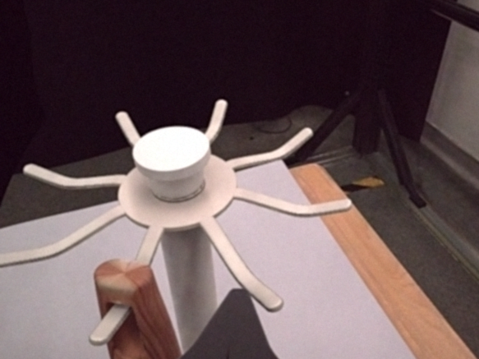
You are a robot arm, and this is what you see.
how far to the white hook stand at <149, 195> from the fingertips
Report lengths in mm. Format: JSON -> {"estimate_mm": 51}
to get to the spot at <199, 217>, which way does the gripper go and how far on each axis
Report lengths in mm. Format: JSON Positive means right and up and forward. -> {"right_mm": -14, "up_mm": 11, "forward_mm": 28}
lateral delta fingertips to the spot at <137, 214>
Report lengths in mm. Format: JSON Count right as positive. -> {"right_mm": -34}
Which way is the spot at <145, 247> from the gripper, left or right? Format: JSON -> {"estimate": "left"}
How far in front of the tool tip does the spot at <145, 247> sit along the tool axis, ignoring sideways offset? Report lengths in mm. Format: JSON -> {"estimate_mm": 17}
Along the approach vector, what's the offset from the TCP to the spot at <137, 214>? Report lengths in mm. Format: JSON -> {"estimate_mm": 29}
